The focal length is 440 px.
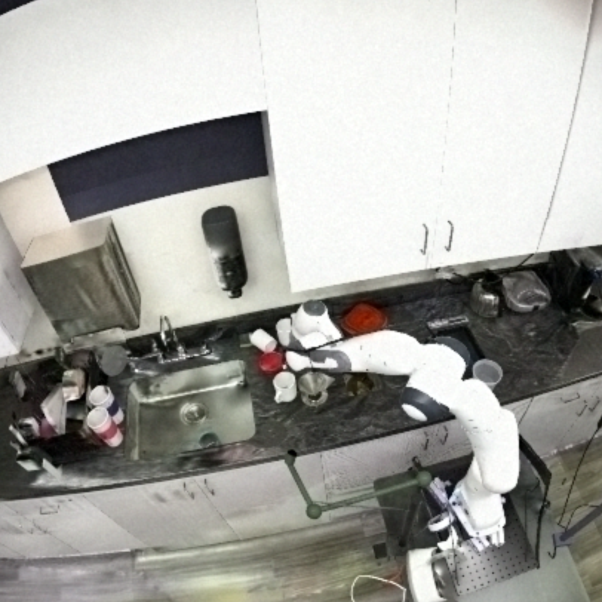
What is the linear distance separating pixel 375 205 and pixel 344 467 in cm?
101.6

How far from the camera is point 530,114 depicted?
41.61 inches

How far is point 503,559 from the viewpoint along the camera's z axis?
1.160 meters

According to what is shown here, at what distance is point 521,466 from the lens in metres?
1.415

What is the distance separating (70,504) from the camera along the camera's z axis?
4.883 feet

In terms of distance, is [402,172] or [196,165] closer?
[402,172]

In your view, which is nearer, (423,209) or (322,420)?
(423,209)

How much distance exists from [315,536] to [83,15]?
225.7 cm

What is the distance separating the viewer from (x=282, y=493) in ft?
5.528

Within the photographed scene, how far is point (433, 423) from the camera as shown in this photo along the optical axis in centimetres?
150.3

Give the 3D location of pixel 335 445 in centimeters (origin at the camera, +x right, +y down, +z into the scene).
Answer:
(11.8, 50.3, 147.1)

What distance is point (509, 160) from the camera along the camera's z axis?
115.5 centimetres

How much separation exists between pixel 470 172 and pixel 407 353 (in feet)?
1.919

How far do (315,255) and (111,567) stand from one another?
1982 millimetres

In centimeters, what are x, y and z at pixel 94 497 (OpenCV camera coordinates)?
(-82.6, 73.9, 147.0)

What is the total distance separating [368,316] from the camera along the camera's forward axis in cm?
182.7
